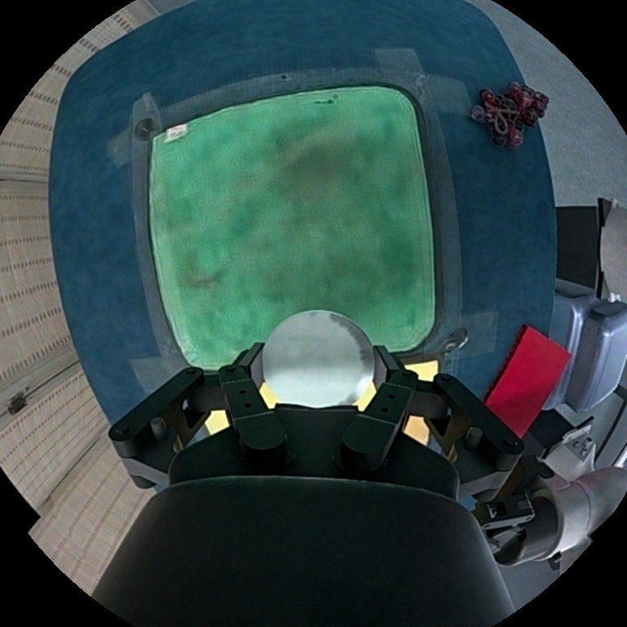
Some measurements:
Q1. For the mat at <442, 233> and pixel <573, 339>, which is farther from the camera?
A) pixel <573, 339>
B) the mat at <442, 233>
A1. A)

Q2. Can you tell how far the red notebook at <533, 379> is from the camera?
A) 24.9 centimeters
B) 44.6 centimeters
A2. A)

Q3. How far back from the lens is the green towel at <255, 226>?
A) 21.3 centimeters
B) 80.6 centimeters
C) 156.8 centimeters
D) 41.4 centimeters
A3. A)

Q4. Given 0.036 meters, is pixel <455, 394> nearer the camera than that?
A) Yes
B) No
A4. B)

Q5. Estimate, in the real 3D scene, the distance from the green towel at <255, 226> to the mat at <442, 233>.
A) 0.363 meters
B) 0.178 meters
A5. B)

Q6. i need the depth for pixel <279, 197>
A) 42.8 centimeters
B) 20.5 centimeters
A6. B)

